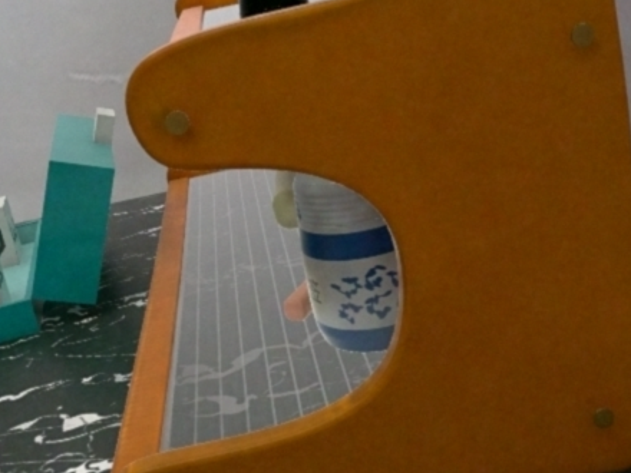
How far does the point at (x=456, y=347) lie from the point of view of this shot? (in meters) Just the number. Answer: 0.308
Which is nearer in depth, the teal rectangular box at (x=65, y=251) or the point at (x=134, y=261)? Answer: teal rectangular box at (x=65, y=251)
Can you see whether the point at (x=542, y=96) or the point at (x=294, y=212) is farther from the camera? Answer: point at (x=294, y=212)
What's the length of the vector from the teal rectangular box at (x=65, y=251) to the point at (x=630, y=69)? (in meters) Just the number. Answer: 0.334
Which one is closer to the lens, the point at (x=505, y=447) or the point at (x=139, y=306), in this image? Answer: point at (x=505, y=447)
